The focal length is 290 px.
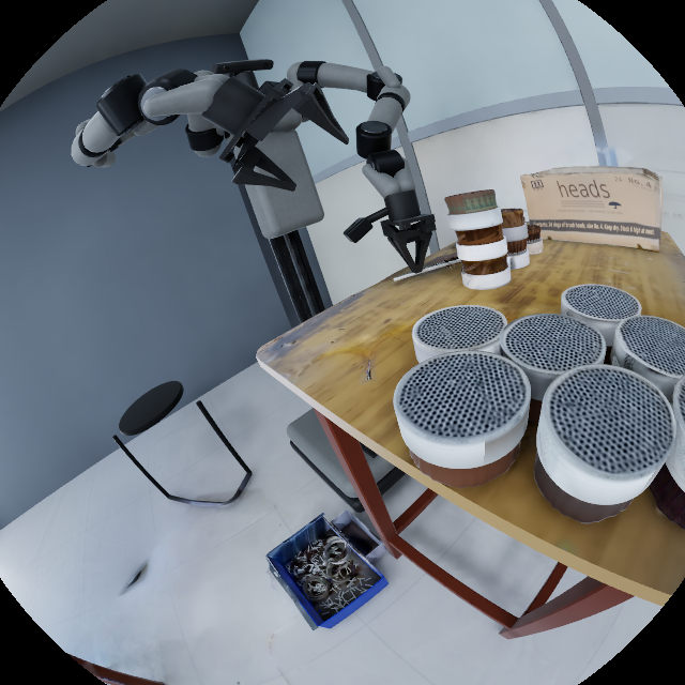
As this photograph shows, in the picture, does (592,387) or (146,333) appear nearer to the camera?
(592,387)

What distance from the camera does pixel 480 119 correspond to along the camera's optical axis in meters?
0.82

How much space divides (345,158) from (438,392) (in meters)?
1.82

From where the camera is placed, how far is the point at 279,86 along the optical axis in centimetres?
19.3

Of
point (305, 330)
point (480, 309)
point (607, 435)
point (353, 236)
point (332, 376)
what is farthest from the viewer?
point (305, 330)

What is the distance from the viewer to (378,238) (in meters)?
1.72

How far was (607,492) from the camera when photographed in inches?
3.00

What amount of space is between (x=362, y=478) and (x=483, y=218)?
48.1 centimetres

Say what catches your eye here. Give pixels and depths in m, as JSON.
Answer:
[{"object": "blue bin", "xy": [313, 532], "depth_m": 0.816}, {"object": "black stool", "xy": [169, 394], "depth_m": 1.092}, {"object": "small rectangular container", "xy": [359, 541], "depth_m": 0.788}, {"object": "brown cardboard box", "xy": [628, 208], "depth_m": 0.319}]

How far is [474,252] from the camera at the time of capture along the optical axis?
14.68 inches

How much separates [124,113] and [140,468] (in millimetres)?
1398

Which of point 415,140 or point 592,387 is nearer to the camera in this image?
point 592,387

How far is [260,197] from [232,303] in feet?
5.21

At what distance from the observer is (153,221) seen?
1580 millimetres

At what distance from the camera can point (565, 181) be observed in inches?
16.20

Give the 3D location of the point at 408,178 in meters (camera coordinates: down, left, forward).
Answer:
(-0.271, -0.109, 0.411)

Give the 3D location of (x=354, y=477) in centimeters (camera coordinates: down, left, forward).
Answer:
(24.7, -2.2, 48.3)

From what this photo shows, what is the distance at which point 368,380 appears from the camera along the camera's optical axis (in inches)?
11.35
